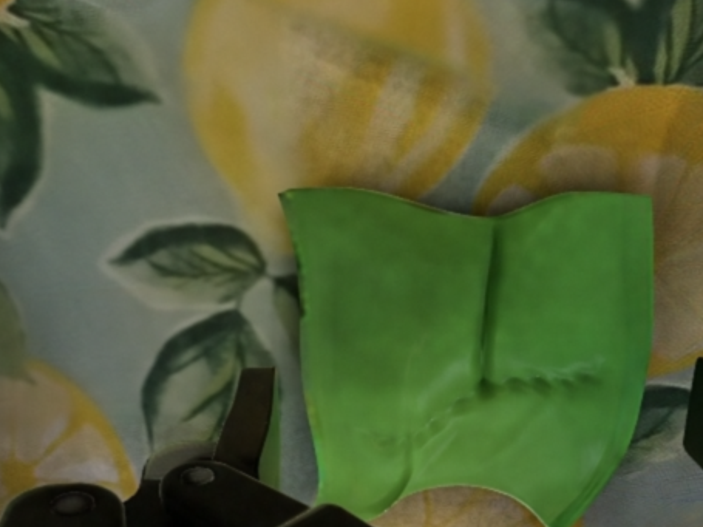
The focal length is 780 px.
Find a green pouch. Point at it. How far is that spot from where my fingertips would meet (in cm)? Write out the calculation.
Where the fingertips would meet: pixel (476, 381), depth ≈ 17.3 cm
Green pouch: pixel (424, 346), depth ≈ 17.6 cm
Ahead = object depth − fingertip depth = 17.6 − 17.3 = 0.3 cm
Right of the fingertips ≈ -1.1 cm
Down from the fingertips ≈ -0.8 cm
Distance = √(ahead² + right² + down²) = √(0.3² + (-1.1)² + (-0.8)²) = 1.4 cm
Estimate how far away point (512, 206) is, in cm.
18.9
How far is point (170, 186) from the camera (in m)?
0.184
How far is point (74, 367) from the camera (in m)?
0.202
